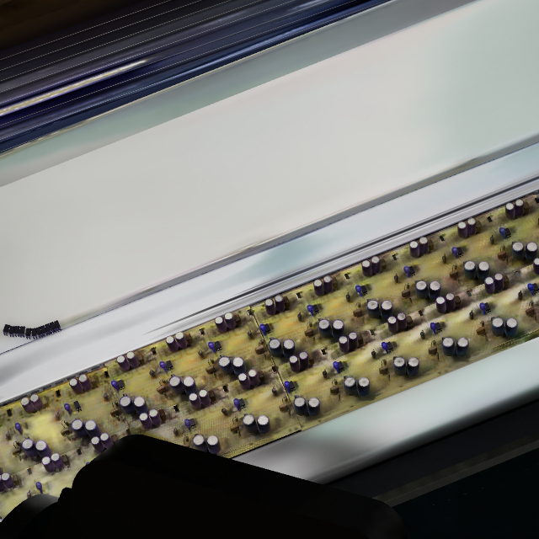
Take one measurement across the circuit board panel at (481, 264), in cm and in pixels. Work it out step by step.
Actual span ≈ 13.6 cm
Edge pixels: (464, 221), (513, 346)
Apparent span = √((513 - 464)² + (346 - 221)²) = 134 px
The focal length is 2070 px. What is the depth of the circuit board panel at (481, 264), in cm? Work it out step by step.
Distance from the camera = focal length × actual span / apparent span = 2070 × 13.6 / 134 = 210.1 cm
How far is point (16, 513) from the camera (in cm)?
123.2
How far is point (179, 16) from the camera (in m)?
2.17
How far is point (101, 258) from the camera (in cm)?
208.5
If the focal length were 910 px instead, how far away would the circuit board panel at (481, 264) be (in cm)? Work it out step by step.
Distance from the camera = focal length × actual span / apparent span = 910 × 13.6 / 134 = 92.4 cm
